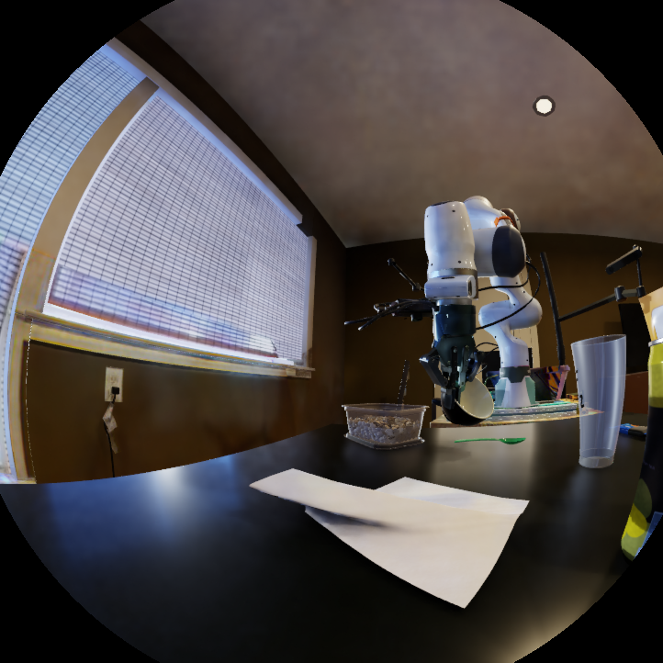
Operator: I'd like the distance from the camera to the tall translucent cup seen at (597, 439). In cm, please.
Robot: 17.8cm
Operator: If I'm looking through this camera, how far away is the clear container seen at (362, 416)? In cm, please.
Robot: 52.8cm
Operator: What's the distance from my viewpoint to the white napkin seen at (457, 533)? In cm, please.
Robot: 13.3cm
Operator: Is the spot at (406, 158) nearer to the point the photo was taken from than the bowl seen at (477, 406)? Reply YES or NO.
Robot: NO
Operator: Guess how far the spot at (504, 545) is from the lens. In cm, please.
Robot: 10.9cm
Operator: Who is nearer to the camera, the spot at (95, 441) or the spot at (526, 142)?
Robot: The spot at (95, 441)
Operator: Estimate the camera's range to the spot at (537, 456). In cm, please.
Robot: 28.3cm
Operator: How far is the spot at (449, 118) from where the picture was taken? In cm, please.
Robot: 110.3cm
